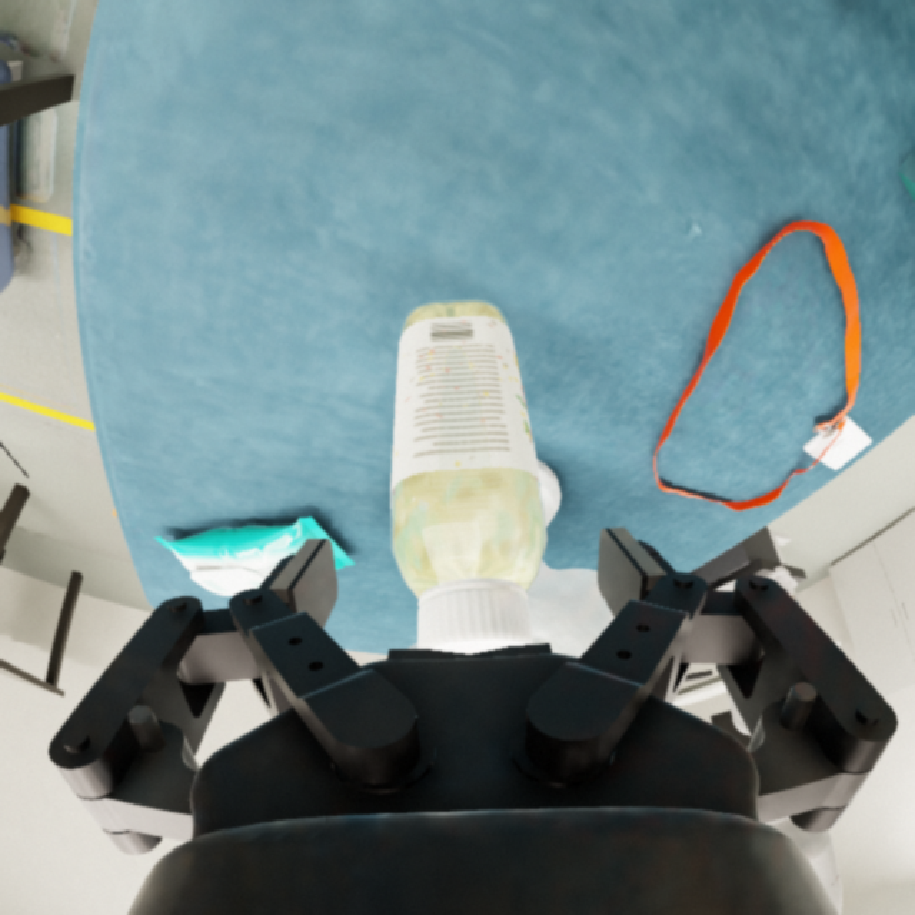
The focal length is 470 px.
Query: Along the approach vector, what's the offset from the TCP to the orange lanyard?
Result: 0.08 metres
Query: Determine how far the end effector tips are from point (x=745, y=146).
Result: 0.23 metres
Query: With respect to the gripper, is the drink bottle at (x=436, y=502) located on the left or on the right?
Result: left
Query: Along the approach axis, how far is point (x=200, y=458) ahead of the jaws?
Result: 0.19 metres
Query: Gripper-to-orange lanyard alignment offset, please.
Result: 0.23 metres to the right, 0.14 metres up
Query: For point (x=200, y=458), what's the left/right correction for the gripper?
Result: 0.21 metres to the left
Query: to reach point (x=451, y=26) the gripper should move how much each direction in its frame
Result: 0.01 metres to the left, 0.20 metres up, 0.02 metres forward
